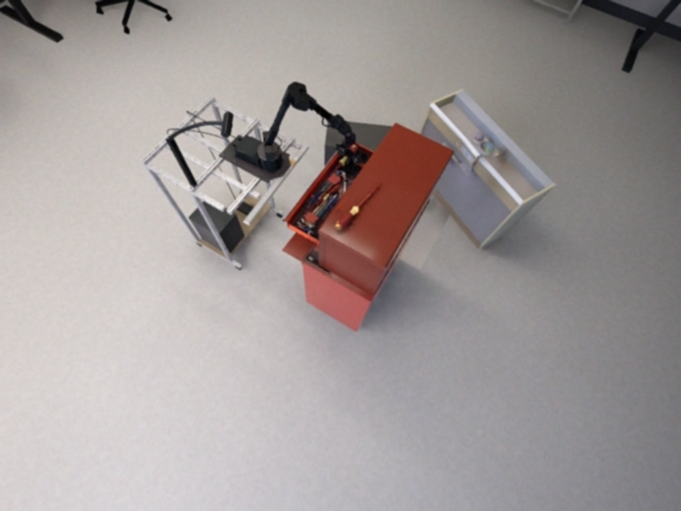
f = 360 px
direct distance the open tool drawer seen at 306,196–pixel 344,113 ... 1.59 m
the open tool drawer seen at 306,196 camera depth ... 1.47 m
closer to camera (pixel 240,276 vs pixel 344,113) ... pixel 240,276
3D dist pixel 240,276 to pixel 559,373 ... 1.96 m
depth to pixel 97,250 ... 2.21 m
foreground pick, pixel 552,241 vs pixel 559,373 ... pixel 559,373
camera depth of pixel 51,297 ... 2.07 m
